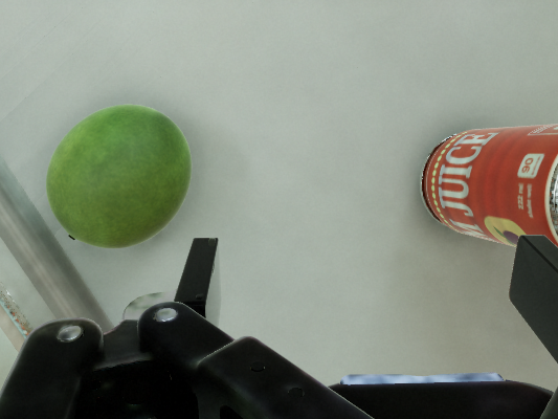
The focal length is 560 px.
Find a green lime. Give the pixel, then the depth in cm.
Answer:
(131,202), 21.5 cm

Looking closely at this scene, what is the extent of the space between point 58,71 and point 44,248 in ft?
0.269

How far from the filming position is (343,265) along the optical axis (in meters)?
0.301

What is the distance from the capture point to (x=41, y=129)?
0.844ft

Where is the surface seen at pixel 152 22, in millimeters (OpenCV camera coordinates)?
(-60, -88, 264)

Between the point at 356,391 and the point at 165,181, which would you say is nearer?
the point at 356,391

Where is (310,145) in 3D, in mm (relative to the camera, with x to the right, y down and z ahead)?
(16, -33, 289)

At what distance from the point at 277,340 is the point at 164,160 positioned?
0.124m

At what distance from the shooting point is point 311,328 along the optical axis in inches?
11.80

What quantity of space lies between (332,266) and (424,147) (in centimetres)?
8.2

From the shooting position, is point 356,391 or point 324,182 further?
point 324,182

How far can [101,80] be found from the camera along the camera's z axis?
10.29 inches

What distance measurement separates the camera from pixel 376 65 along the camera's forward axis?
294mm

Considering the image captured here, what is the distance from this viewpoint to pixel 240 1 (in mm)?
273

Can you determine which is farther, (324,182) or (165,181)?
(324,182)

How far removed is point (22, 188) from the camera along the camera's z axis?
257mm

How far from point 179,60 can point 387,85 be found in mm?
109

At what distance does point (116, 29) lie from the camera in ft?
0.855
